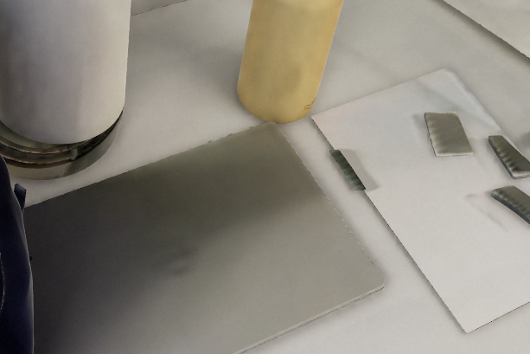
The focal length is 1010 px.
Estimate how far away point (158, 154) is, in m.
1.081
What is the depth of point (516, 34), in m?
1.272
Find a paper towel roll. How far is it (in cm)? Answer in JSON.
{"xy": [78, 36], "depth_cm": 88.7}
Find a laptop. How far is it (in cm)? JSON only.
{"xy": [222, 280], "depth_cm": 97.9}
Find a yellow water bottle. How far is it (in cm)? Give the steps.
Location: (305, 23)
Endpoints: (246, 35), (329, 50)
Span in the image = √((329 - 246)² + (50 - 35)²) = 84 px
Physical span ≈ 9.0 cm
Depth = focal length × physical span / span in the image = 1010 × 9.0 / 84 = 108.2 cm
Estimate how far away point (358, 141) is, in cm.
113.3
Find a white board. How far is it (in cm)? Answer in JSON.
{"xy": [436, 171], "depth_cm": 112.5}
